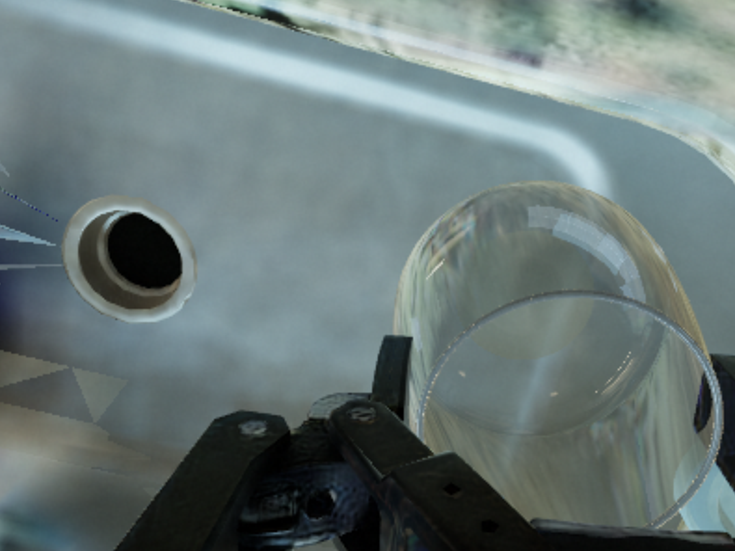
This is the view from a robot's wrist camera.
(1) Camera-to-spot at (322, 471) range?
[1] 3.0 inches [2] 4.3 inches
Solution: 2
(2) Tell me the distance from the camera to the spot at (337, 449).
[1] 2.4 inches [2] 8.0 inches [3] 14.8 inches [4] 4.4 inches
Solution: 4
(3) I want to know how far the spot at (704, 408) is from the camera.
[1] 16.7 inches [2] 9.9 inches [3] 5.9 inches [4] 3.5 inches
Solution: 3
